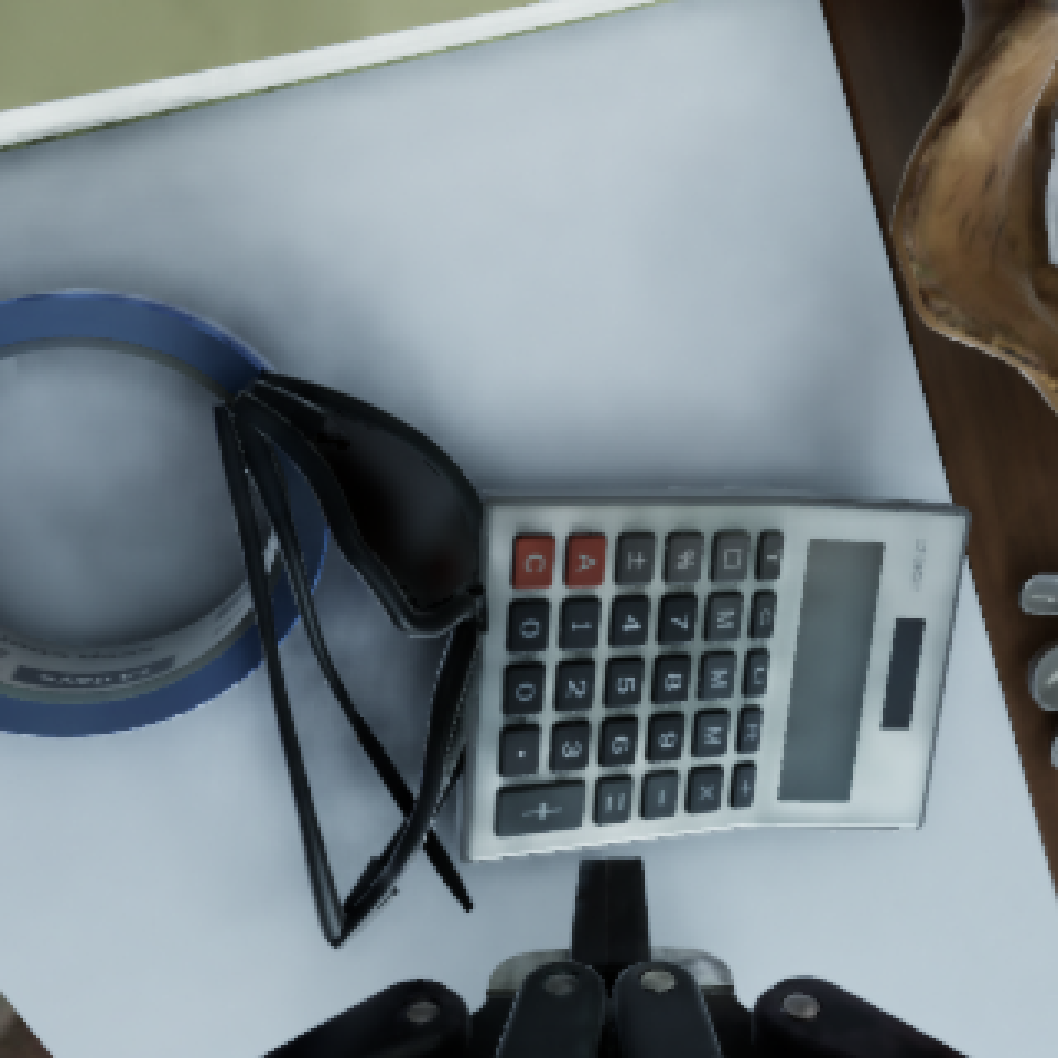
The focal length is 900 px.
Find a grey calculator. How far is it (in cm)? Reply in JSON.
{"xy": [662, 600], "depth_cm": 24.8}
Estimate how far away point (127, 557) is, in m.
0.21
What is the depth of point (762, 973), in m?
0.31
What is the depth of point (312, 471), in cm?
18.3
